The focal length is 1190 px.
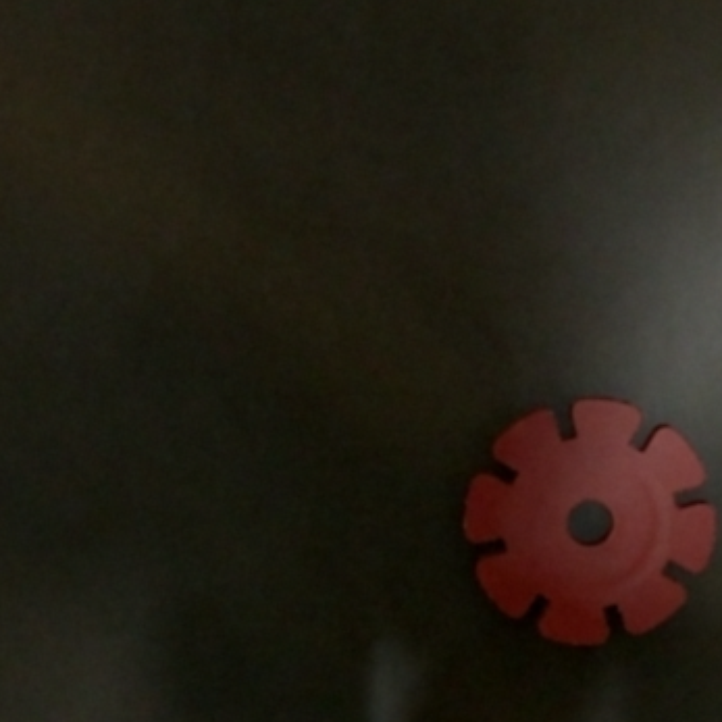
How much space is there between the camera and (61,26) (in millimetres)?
152

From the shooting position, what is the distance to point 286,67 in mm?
151

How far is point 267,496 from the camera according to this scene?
156mm

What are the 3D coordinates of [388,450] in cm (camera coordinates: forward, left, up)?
(15.4, -0.4, -1.2)

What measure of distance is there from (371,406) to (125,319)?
0.110 ft

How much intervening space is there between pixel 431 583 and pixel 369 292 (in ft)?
0.13

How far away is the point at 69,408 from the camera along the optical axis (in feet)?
0.51

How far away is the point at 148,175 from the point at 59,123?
0.01 metres

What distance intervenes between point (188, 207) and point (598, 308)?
54 millimetres

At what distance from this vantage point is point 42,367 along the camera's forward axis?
156mm

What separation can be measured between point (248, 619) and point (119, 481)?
0.03 metres

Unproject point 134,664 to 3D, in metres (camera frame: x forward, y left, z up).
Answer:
(0.159, 0.030, -0.040)

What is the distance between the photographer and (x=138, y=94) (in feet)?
0.50

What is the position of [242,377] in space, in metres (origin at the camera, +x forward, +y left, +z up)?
(0.155, 0.015, -0.002)

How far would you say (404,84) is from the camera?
0.15 metres

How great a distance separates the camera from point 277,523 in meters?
0.16

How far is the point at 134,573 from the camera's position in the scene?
0.518 ft
